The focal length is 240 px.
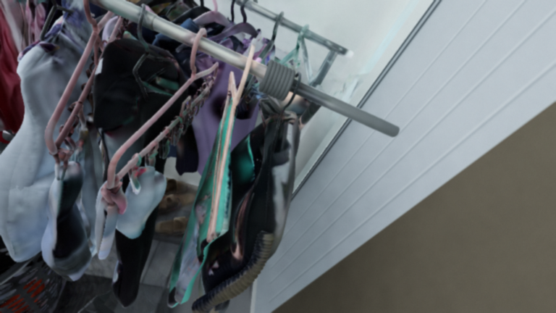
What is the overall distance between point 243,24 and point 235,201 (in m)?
0.471

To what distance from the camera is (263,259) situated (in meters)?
0.348

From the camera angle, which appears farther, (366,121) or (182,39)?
(366,121)

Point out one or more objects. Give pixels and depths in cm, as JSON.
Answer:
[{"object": "peach hanger", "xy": [215, 208], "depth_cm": 34.0}, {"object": "black laundry basket", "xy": [5, 261], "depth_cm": 93.1}]

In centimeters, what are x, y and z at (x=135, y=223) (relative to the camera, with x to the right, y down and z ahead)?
(-23.9, 11.2, 40.7)

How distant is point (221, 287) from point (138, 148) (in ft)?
0.826

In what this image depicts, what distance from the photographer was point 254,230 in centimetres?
36.4

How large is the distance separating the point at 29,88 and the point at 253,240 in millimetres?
369

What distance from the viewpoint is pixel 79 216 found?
452mm

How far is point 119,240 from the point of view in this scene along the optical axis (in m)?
0.519

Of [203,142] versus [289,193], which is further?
[203,142]

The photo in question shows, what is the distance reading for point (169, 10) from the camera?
2.169ft

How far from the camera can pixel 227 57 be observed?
36.6 centimetres

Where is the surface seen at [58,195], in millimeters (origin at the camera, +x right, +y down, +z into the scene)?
(-333, 60, 369)

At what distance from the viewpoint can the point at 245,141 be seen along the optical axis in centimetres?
57.5

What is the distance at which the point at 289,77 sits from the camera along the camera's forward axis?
36.4 centimetres

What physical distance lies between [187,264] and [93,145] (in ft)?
0.955
